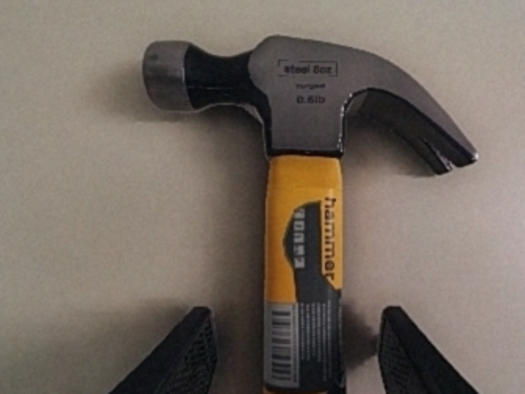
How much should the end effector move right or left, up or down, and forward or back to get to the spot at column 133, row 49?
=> The move is 6.6cm left, 8.9cm up and 5.4cm forward.
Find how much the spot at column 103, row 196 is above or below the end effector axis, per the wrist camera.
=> Approximately 3.7cm up.
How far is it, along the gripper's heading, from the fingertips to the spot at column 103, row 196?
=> Approx. 2.6cm.
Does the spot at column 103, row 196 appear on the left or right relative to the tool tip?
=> Easy: left.
